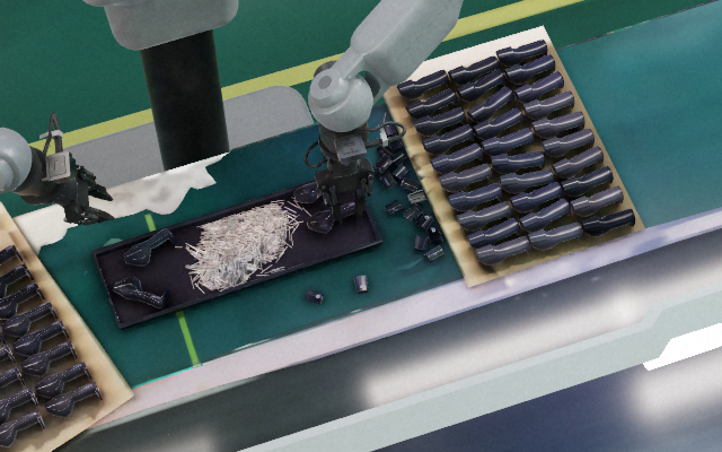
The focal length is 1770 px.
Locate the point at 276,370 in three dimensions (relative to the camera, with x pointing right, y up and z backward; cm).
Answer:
(-13.5, -23.1, -284.4)

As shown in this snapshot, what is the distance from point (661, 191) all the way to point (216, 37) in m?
1.47

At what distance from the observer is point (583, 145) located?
303.8 centimetres

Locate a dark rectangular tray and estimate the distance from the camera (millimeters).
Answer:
[341,238], 2954 millimeters

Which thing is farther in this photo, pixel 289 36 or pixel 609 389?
pixel 289 36

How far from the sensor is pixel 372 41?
2.63 m

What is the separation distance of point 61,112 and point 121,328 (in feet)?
4.18

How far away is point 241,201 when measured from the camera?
2994 mm

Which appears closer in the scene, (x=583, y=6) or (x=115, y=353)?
(x=115, y=353)

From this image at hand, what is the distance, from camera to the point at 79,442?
2.79 meters

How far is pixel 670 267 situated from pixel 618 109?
1.039 ft

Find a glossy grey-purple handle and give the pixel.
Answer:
[581,209]

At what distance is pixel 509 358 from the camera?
284.9cm

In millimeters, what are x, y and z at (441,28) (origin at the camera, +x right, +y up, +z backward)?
(121, 296, -2662)

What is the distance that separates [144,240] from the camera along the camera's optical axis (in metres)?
2.95

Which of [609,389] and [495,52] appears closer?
[609,389]

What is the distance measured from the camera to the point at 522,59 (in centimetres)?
309.7

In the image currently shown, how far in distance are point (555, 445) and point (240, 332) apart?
21.19 inches

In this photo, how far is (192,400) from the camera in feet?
9.25
